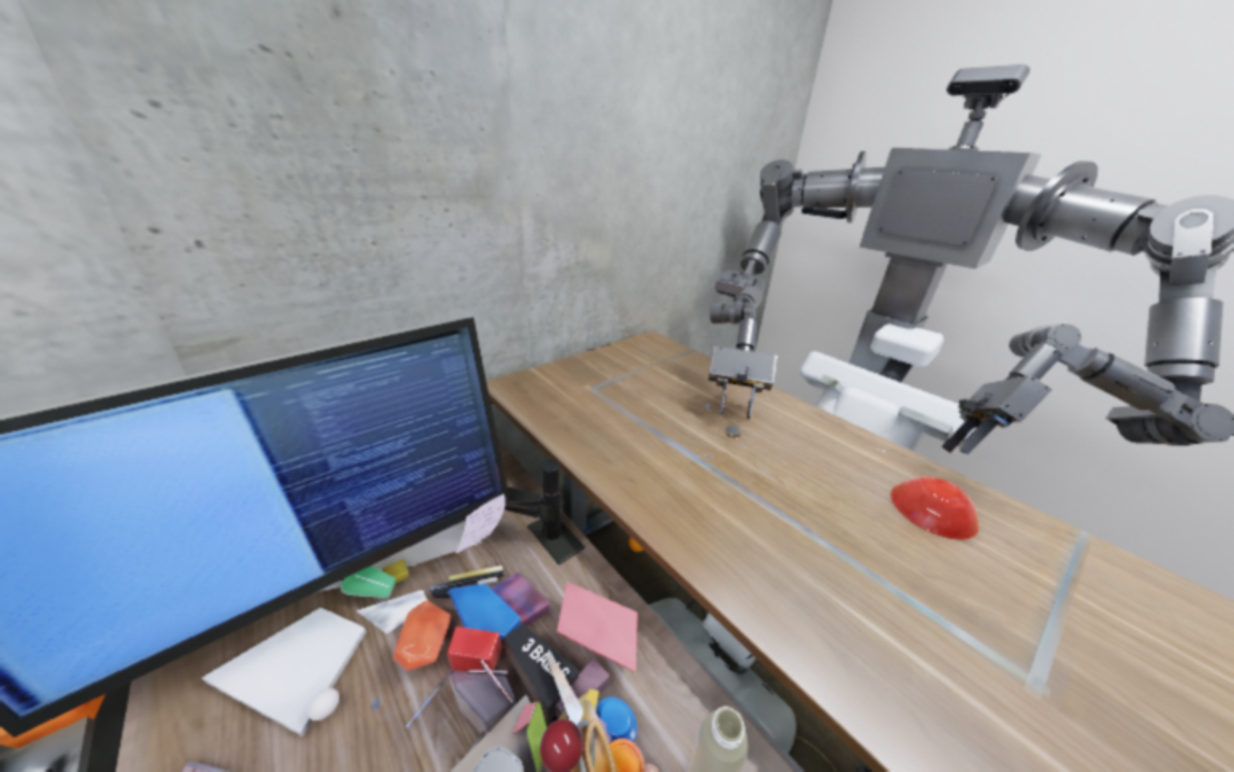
Seen from the camera, of the red bowl and the bottle at column 714, row 747 the further one is the red bowl.
In reality, the pink rectangular slab is 10cm wide.
The estimate for the length of the pink rectangular slab is 14cm.
In camera coordinates, the black container at column 527, row 668 has a depth of 66cm.
